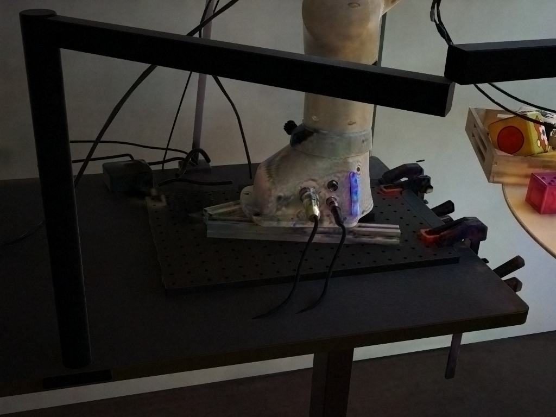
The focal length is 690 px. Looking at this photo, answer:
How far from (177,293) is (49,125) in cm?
35.9

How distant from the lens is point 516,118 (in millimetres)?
1282

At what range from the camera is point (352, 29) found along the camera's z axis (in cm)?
91.5

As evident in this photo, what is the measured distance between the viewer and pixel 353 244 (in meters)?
1.092

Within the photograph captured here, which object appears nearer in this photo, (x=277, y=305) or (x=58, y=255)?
(x=58, y=255)

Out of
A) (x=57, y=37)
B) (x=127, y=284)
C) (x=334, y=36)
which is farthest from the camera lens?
(x=127, y=284)

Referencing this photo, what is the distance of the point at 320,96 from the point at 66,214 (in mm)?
457

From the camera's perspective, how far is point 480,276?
1.042 meters

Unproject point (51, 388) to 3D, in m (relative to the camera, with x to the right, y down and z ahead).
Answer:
(-0.268, 0.213, 0.815)

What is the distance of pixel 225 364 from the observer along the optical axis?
0.866 meters

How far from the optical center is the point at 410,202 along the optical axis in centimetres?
126.6

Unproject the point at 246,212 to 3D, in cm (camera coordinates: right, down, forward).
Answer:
(-5.1, 0.7, 110.7)

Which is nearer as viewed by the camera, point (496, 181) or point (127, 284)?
point (127, 284)

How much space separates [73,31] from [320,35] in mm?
400

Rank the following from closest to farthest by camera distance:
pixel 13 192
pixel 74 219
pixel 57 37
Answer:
pixel 57 37, pixel 74 219, pixel 13 192

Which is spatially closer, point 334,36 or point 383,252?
point 334,36

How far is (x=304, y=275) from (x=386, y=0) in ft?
1.384

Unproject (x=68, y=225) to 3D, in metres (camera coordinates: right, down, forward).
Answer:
(-0.224, 0.018, 0.734)

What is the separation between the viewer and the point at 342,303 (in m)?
0.964

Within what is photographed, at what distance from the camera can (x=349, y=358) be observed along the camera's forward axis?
125.8 centimetres

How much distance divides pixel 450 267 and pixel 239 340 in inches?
14.71

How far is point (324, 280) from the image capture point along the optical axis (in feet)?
3.332

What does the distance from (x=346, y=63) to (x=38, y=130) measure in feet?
1.071
